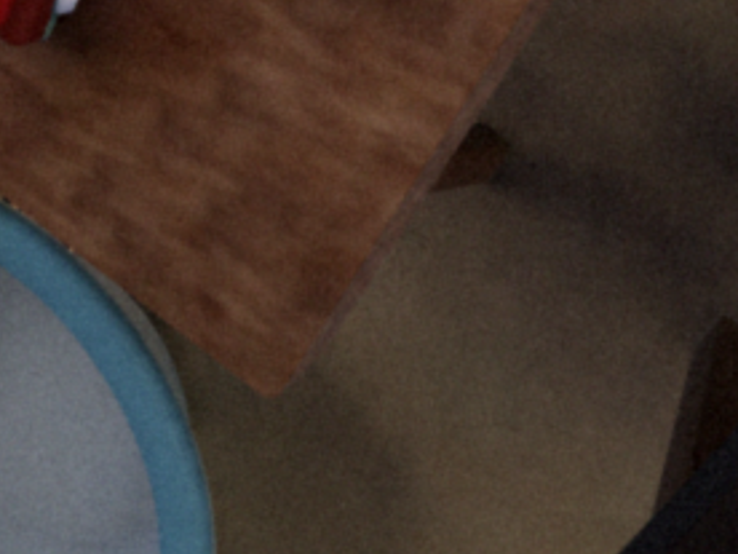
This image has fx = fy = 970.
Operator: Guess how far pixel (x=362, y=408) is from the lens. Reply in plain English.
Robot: About 67.2 centimeters.
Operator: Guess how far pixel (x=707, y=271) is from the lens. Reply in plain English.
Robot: About 54.3 centimeters.
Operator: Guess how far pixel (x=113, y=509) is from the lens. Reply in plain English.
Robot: About 79.5 centimeters.
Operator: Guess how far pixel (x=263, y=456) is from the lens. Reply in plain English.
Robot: About 72.2 centimeters.
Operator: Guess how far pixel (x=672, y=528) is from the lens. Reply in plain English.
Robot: About 23.0 centimeters.
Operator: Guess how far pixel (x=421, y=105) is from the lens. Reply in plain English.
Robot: About 24.8 centimeters.
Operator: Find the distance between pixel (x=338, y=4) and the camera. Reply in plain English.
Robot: 24.7 centimeters, roughly.
